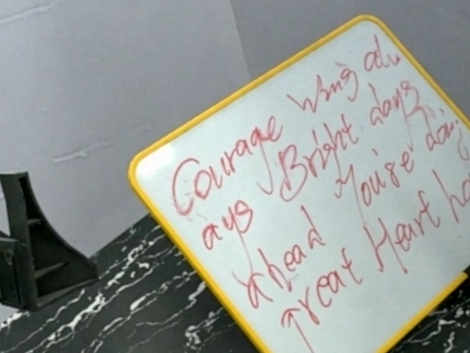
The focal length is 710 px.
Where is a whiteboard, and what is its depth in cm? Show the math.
Position in the image: (407, 197)
Edges: (236, 92), (429, 311)
Apparent size = sqrt((429 - 236)^2 + (311 - 92)^2) = 292 px
Real size: about 27.3 cm
Depth = focal length * real size / apparent size = 710 * 27.3 / 292 = 66.4 cm
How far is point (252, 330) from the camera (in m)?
0.609
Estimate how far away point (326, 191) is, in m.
0.675
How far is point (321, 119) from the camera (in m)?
0.701
